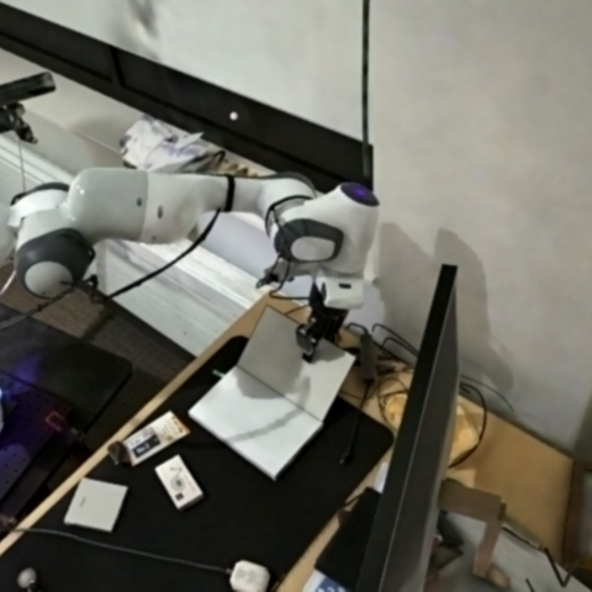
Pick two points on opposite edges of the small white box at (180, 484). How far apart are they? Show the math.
Real span ~ 9.5 cm
Opposite edges: (166, 461), (192, 504)
Span in pixels = sqrt((192 - 166)**2 + (504 - 461)**2) = 50 px
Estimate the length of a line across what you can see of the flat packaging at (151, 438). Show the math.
Real span ~ 14.6 cm
Opposite edges: (112, 459), (181, 422)
Span in pixels = sqrt((181 - 112)**2 + (459 - 422)**2) = 78 px
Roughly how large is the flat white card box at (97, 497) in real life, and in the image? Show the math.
Real span ~ 8.4 cm
Opposite edges: (91, 527), (101, 482)
Span in pixels = sqrt((101 - 91)**2 + (527 - 482)**2) = 46 px
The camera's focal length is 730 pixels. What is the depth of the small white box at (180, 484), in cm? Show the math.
Distance from the camera = focal length * real span / span in pixels = 730 * 9.5 / 50 = 138.7 cm
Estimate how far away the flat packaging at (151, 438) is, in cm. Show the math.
Distance from the camera = focal length * real span / span in pixels = 730 * 14.6 / 78 = 136.6 cm
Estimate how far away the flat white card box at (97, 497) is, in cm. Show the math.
Distance from the camera = focal length * real span / span in pixels = 730 * 8.4 / 46 = 133.3 cm
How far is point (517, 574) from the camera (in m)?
1.11
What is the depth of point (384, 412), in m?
1.36
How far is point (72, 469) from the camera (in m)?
2.23
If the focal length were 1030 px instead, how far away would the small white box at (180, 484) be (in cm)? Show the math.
Distance from the camera = focal length * real span / span in pixels = 1030 * 9.5 / 50 = 195.7 cm
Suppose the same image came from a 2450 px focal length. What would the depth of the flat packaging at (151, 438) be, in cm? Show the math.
Distance from the camera = focal length * real span / span in pixels = 2450 * 14.6 / 78 = 458.6 cm
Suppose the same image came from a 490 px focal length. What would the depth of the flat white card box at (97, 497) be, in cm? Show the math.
Distance from the camera = focal length * real span / span in pixels = 490 * 8.4 / 46 = 89.5 cm
